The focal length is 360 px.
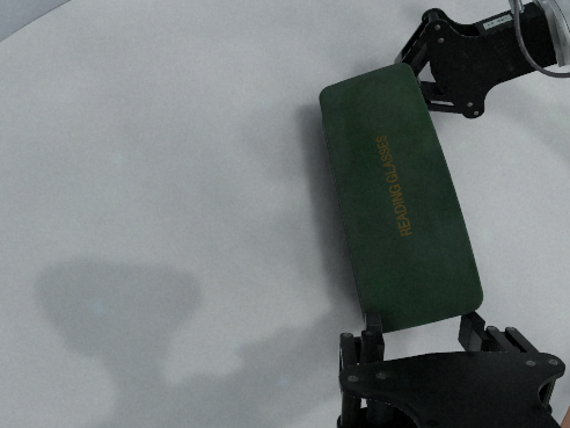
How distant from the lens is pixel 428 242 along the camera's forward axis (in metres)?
0.182

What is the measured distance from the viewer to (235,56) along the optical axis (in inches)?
10.55

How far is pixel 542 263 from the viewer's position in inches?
10.07

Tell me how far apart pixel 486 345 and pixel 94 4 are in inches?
15.37

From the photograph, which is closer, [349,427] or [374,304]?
[349,427]

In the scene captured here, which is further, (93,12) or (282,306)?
(93,12)

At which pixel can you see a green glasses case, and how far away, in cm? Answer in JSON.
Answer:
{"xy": [407, 202], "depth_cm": 19.1}

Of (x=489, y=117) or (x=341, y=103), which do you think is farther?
(x=489, y=117)

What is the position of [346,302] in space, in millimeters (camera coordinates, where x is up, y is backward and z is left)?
(-55, -220, -38)

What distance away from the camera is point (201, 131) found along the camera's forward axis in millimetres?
241

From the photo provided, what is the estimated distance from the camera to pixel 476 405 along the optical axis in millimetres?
92

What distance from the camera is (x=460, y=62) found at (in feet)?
0.702

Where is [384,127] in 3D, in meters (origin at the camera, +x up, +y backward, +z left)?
(0.052, -0.206, -0.059)

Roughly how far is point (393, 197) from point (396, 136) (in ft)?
0.123

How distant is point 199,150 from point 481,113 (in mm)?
211

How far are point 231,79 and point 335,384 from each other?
22.3 cm

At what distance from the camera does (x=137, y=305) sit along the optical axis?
198 mm

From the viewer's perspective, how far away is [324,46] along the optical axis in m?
0.288
